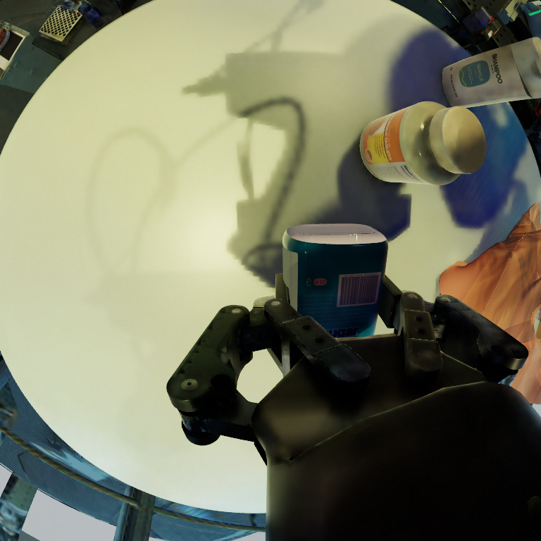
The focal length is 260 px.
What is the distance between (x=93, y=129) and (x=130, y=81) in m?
0.051

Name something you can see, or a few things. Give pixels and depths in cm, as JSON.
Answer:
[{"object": "white shampoo bottle", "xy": [479, 86], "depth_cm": 13.2}]

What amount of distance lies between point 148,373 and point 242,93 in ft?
0.943

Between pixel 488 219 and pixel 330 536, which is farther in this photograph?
pixel 488 219

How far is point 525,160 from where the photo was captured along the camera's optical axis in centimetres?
20.4

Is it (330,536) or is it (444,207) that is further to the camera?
(444,207)

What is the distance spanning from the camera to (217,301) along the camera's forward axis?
0.756ft

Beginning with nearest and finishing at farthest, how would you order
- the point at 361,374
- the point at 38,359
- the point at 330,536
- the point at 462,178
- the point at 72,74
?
the point at 330,536, the point at 361,374, the point at 72,74, the point at 462,178, the point at 38,359

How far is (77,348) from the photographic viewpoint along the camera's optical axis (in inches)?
9.30

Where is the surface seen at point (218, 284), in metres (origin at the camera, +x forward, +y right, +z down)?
(0.225, -0.045, 0.012)

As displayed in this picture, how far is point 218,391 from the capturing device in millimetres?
73

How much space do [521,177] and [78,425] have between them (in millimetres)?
725

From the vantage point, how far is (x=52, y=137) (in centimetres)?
15.9

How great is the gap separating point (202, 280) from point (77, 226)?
0.427 ft

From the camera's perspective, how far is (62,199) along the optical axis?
0.182 metres

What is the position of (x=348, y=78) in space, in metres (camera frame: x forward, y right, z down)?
(0.171, 0.064, -0.159)

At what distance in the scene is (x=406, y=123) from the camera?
12.5 centimetres

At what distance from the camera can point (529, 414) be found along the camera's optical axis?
2.6cm
